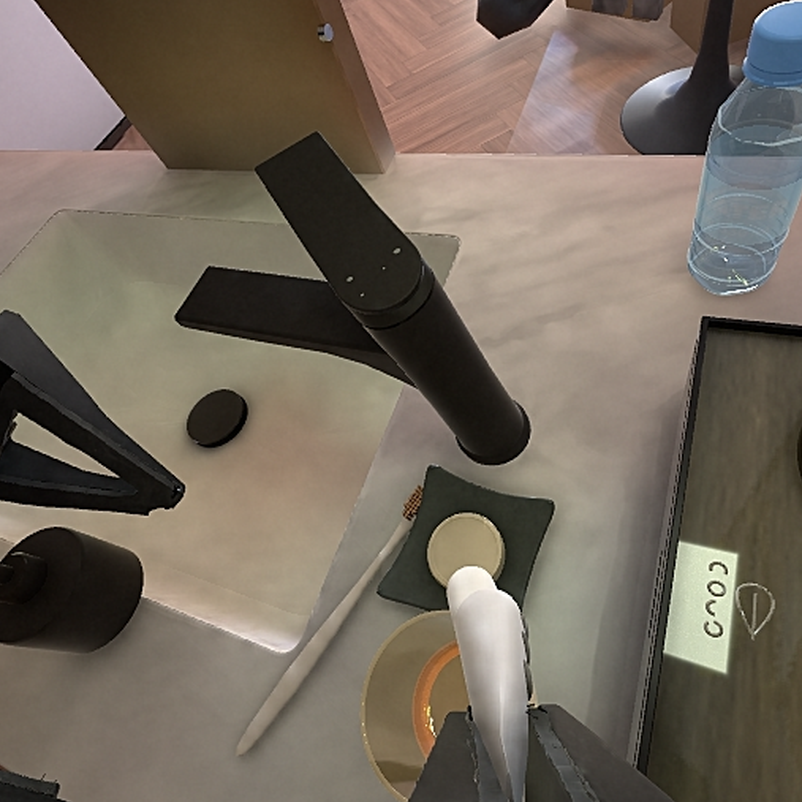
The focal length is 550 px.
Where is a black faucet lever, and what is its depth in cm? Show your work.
Position in the image: (307, 200)
Endpoints: (310, 257), (380, 208)
Span in the image = √((380 - 310)² + (257 - 208)²) = 85 px
Physical span ≈ 4.3 cm
Depth = focal length × physical span / span in the image = 550 × 4.3 / 85 = 27.8 cm
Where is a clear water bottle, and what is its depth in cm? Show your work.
Position in the image: (777, 144)
Endpoints: (703, 166), (800, 198)
Span in the image = √((800 - 703)² + (198 - 166)²) = 102 px
Physical span ≈ 5.7 cm
Depth = focal length × physical span / span in the image = 550 × 5.7 / 102 = 30.7 cm
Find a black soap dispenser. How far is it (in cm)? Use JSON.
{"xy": [106, 593], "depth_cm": 34.4}
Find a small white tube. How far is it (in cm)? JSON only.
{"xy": [506, 641], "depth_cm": 7.2}
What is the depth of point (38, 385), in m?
0.172
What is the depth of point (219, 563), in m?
0.499
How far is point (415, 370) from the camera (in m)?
0.288
